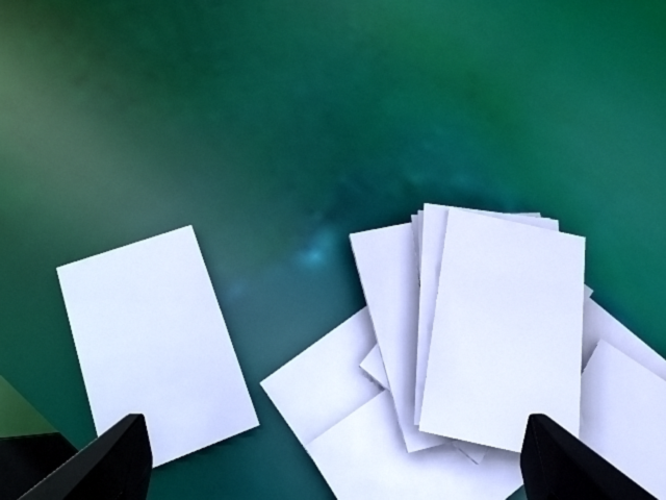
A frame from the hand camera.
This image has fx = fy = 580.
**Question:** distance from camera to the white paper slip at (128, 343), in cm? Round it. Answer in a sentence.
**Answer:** From the lens, the white paper slip at (128, 343) is about 21 cm away.

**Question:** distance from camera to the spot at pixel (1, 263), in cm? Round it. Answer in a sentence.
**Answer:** From the lens, the spot at pixel (1, 263) is about 22 cm away.

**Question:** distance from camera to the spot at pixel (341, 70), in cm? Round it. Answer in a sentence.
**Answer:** From the lens, the spot at pixel (341, 70) is about 27 cm away.

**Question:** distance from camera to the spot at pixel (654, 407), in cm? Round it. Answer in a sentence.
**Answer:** From the lens, the spot at pixel (654, 407) is about 21 cm away.

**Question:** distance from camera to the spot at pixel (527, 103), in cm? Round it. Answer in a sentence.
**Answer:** From the lens, the spot at pixel (527, 103) is about 27 cm away.

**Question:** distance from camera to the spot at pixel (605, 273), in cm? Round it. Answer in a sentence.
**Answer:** From the lens, the spot at pixel (605, 273) is about 24 cm away.

